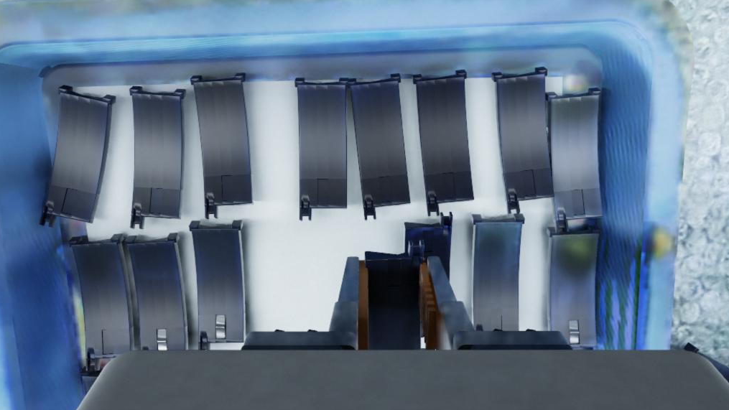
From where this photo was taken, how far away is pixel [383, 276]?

It's about 214 millimeters away.

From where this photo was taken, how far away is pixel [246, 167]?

It's about 258 millimeters away.

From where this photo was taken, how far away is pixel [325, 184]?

It's about 260 millimeters away.

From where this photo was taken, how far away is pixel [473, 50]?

It's about 257 millimeters away.

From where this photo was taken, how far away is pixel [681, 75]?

It's about 226 millimeters away.

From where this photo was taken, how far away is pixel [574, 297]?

It's about 271 millimeters away.

